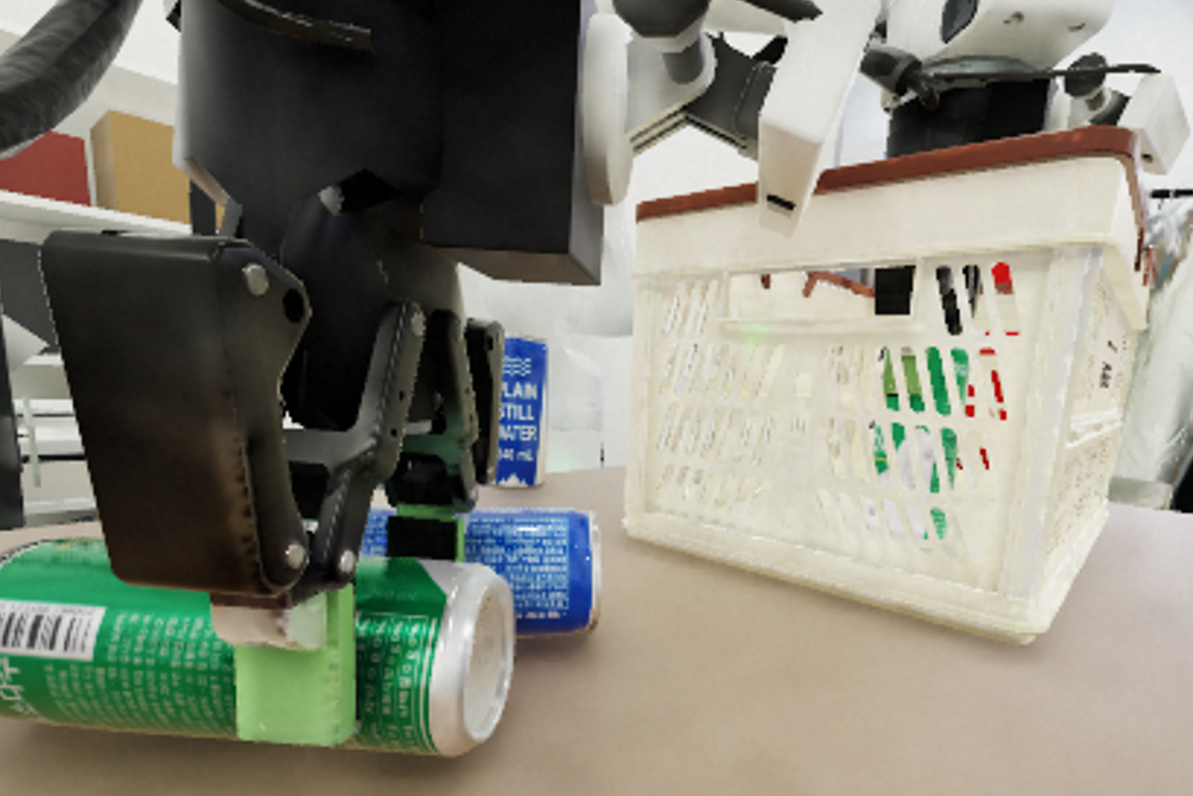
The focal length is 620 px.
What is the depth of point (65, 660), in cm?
15.3
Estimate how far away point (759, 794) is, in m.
0.166
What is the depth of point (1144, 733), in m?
0.208
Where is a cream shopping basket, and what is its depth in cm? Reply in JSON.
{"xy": [789, 333], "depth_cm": 32.9}
